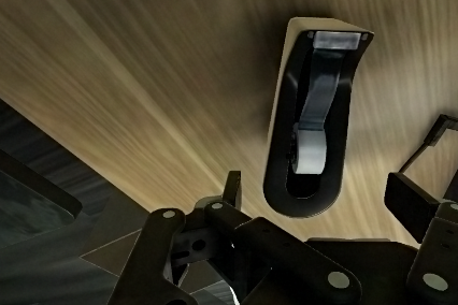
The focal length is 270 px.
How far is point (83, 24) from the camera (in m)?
0.20
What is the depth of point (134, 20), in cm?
19.4
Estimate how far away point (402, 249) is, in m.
0.09
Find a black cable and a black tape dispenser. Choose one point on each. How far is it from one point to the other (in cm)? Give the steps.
Black cable: pixel (445, 124), depth ≈ 24.1 cm
Black tape dispenser: pixel (318, 49), depth ≈ 14.4 cm
Difference in the image plane ≈ 14.0 cm
Depth difference = 24.1 - 14.4 = 9.7 cm
Total distance = √(difference in the image plane² + depth difference²) = √(14.0² + 9.7²) = 17.0 cm
